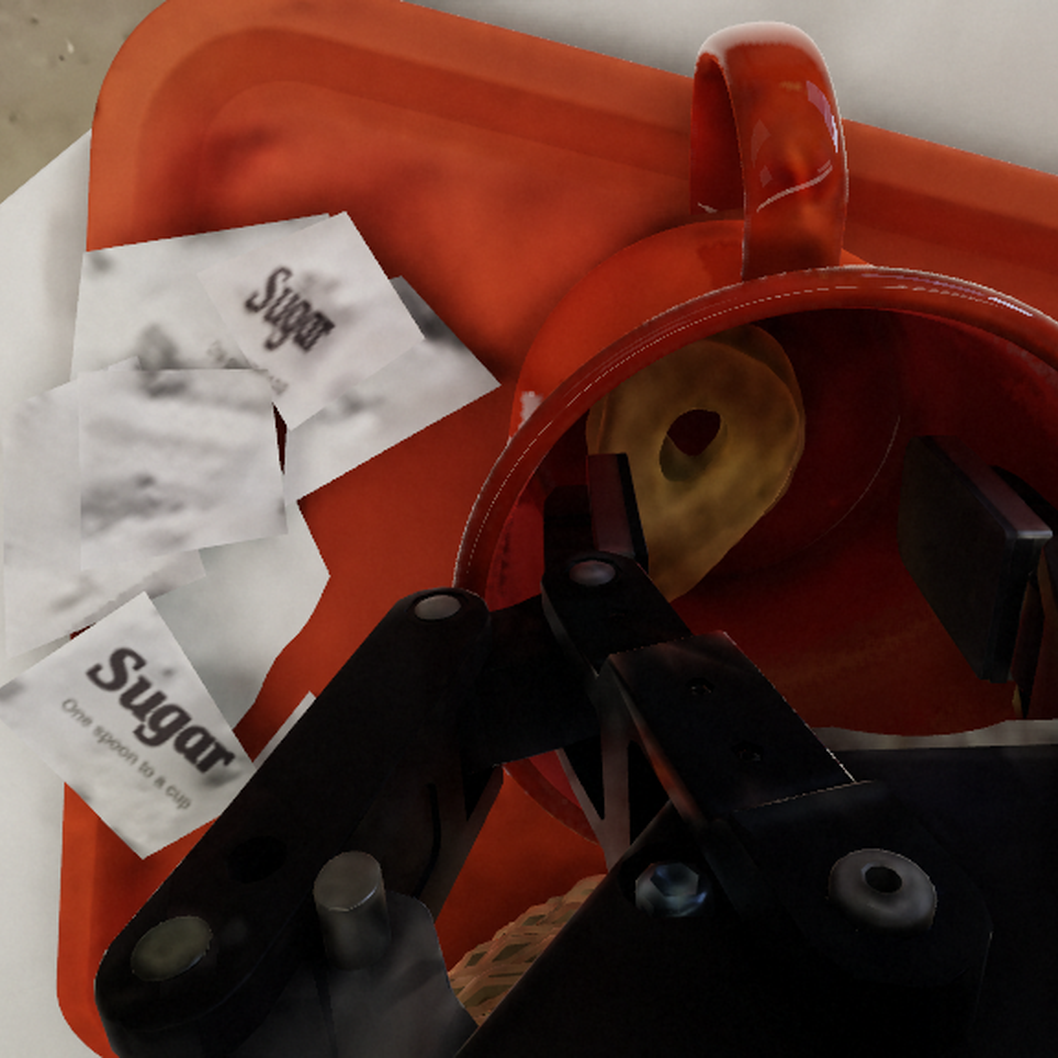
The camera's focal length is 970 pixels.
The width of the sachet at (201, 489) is 3.6 cm.
